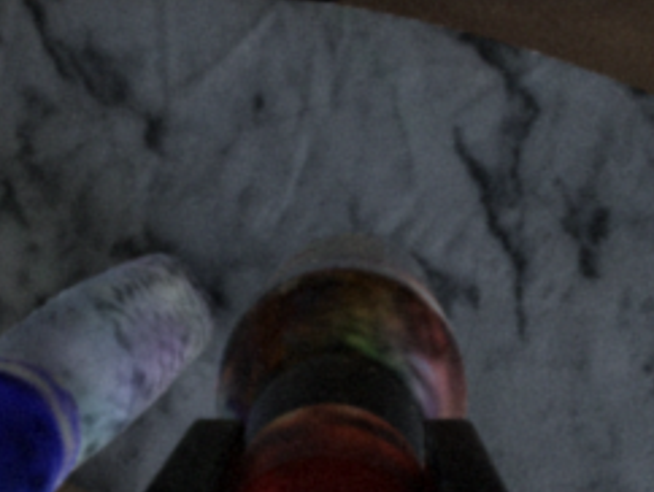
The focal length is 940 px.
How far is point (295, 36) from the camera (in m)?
0.340
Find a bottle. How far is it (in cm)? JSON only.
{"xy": [85, 339], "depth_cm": 23.2}
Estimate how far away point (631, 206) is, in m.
0.339
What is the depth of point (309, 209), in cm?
34.1
